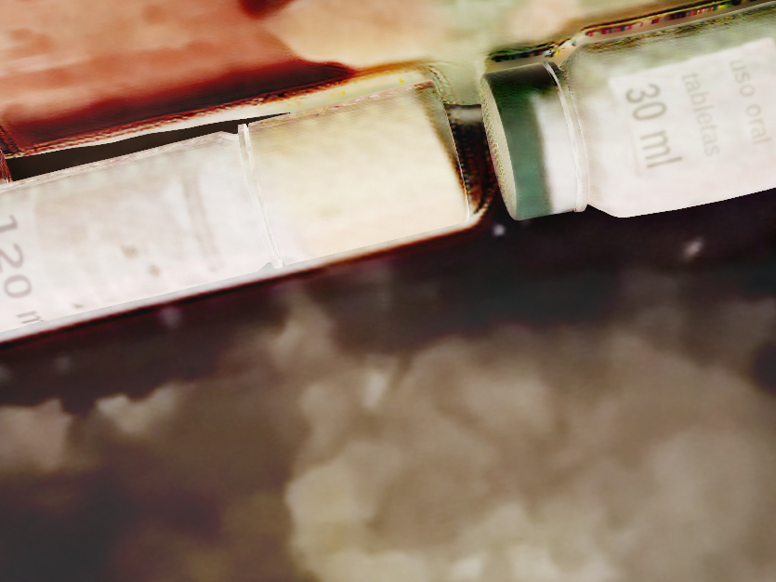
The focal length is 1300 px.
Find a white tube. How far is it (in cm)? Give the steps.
Pixel: (54, 267)
Opposite edges: (81, 165), (116, 304)
Size in the image = √((116 − 81)² + (304 − 165)²) = 143 px
Physical size ≈ 4.2 cm
Depth = focal length × physical size / size in the image = 1300 × 4.2 / 143 = 38.2 cm
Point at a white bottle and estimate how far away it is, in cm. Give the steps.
Pixel: (773, 58)
Opposite edges: (679, 24), (718, 200)
Size in the image = √((718 − 679)² + (200 − 24)²) = 180 px
Physical size ≈ 5.1 cm
Depth = focal length × physical size / size in the image = 1300 × 5.1 / 180 = 36.8 cm
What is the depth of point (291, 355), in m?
0.387
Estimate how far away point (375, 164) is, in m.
0.364
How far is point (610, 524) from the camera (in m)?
0.352
